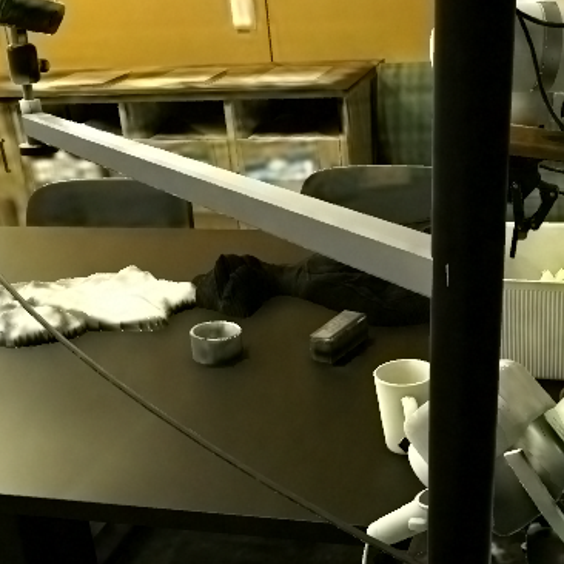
From the lens, point (173,165) is about 0.63 m away.
Between point (214,500) and the white cloth located at (131,302), the object deeper in the scene is the white cloth located at (131,302).
Between point (355,557) and point (489,184), the one more in the foreground is point (489,184).
In camera coordinates, point (410,407) has a depth of 1.20 m.
From where the picture was taken, point (543,265) is about 1.65 m away.
The z-distance from the camera to point (521,264) is 1.66 m.
The 3D distance between the white cloth located at (131,302) and point (410,407) comes to 0.76 m.
